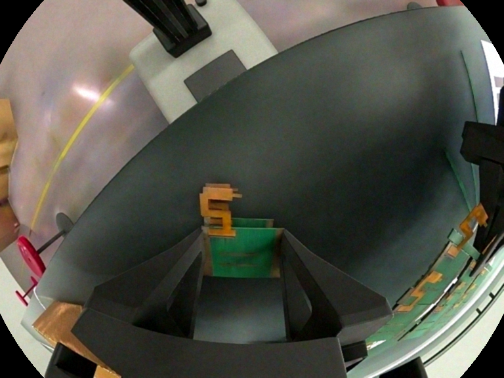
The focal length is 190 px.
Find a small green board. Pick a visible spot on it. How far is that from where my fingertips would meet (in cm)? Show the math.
Where the fingertips would meet: pixel (242, 236), depth ≈ 11.5 cm
Small green board: pixel (222, 244), depth ≈ 10.7 cm
Forward = object depth - fingertip depth = 10.7 - 11.5 = -0.8 cm
Right of the fingertips ≈ -1.1 cm
Down from the fingertips ≈ 0.3 cm
Total distance = sqrt(forward^2 + right^2 + down^2) = sqrt((-0.8)^2 + (-1.1)^2 + 0.3^2) = 1.4 cm
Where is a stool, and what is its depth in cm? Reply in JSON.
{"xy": [61, 219], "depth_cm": 95.3}
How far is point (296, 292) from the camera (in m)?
0.090
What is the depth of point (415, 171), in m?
0.119
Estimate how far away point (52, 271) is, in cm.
16.2
